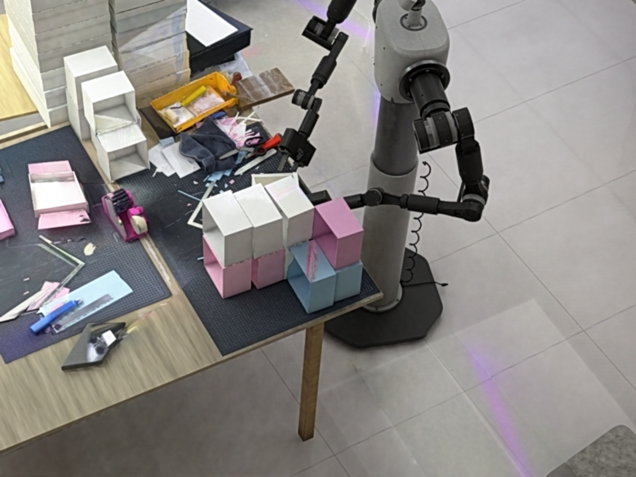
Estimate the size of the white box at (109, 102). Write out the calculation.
Real size ≈ 19.8 cm
Edges: (84, 110), (135, 95)
Size in the image = √((135 − 84)² + (110 − 95)²) = 53 px
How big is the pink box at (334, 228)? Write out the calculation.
Real size ≈ 23.3 cm
Edges: (319, 204), (356, 262)
Size in the image = √((356 − 319)² + (262 − 204)²) = 69 px
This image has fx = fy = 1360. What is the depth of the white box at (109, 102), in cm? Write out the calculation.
Distance from the camera = focal length × real size / size in the image = 1360 × 19.8 / 53 = 508.1 cm
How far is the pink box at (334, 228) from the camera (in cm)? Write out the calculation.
Distance from the camera = focal length × real size / size in the image = 1360 × 23.3 / 69 = 459.2 cm
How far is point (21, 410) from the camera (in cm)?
427.2
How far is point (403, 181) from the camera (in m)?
5.003
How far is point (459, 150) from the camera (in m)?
4.461
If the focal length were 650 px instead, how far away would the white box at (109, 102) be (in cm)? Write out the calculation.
Distance from the camera = focal length × real size / size in the image = 650 × 19.8 / 53 = 242.8 cm
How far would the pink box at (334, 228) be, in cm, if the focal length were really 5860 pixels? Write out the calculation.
Distance from the camera = focal length × real size / size in the image = 5860 × 23.3 / 69 = 1978.8 cm
